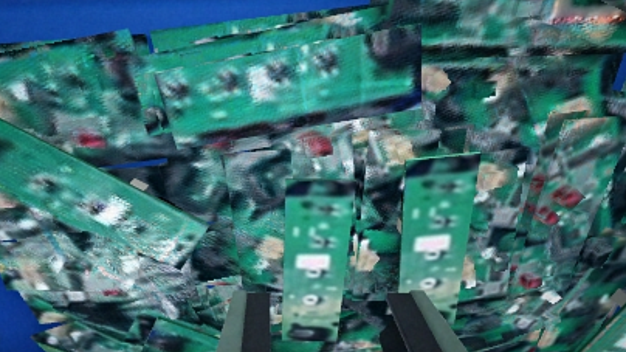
Q: Does the green circuit board at (318, 208) measure less than 5 cm from side to side? (Y/N)
A: Y.
Q: How far into the scene is the green circuit board at (318, 208), counting from the camera?
A: 11.4 cm.
